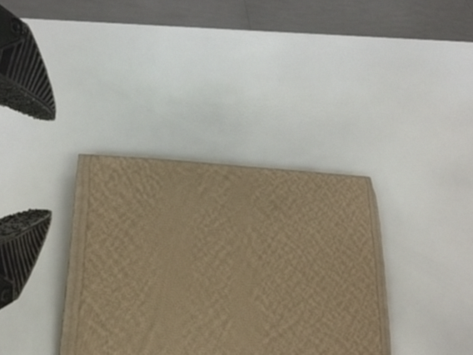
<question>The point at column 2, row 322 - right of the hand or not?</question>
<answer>nope</answer>
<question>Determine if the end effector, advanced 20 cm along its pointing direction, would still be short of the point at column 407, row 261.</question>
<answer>yep</answer>
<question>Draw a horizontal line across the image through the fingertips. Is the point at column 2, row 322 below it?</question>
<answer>yep</answer>
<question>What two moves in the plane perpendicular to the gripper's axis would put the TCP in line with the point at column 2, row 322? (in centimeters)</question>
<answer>left 10.2, down 13.5</answer>
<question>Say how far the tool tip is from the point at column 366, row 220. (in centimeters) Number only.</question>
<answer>36.2</answer>
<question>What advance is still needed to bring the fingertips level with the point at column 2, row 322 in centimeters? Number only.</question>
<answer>12.5</answer>
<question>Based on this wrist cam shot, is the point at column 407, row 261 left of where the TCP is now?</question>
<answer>nope</answer>
